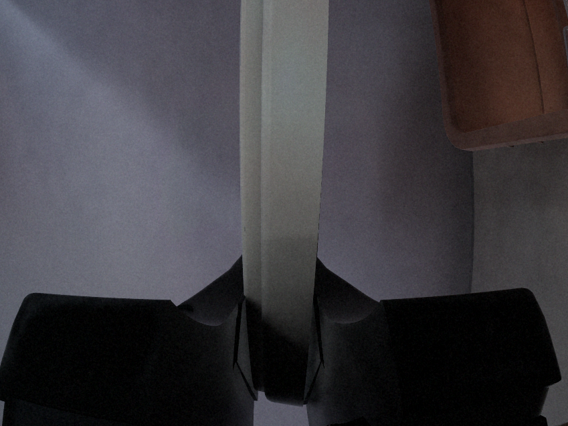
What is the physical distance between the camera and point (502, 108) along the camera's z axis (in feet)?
0.80

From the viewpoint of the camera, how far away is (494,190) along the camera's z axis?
38.9cm

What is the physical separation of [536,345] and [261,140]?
0.06 meters

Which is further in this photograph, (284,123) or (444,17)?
(444,17)

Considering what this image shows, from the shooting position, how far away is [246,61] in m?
0.06

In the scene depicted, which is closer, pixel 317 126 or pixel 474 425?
pixel 474 425

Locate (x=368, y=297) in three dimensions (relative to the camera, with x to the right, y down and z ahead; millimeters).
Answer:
(21, 21, 82)

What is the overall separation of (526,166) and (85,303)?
1.366ft

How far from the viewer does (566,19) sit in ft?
0.72

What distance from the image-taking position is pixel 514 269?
0.35 meters

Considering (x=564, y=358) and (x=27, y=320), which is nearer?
(x=27, y=320)

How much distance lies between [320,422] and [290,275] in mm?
47

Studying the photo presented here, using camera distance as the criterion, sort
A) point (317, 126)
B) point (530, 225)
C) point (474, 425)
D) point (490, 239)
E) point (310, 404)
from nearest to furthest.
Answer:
point (474, 425), point (317, 126), point (310, 404), point (530, 225), point (490, 239)

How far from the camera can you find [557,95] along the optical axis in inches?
9.33

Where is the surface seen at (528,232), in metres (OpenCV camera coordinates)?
(0.273, 0.021, 0.322)

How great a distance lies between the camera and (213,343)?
0.05 m

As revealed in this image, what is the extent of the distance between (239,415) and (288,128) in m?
0.07

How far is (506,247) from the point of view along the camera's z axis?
363 millimetres

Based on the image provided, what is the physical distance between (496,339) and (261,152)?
0.05 m

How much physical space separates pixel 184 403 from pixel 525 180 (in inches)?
16.14

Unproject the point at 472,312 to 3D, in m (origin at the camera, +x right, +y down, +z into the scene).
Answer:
(0.020, 0.011, 0.032)

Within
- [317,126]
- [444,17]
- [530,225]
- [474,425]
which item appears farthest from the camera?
[530,225]

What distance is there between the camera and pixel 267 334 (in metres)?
0.09
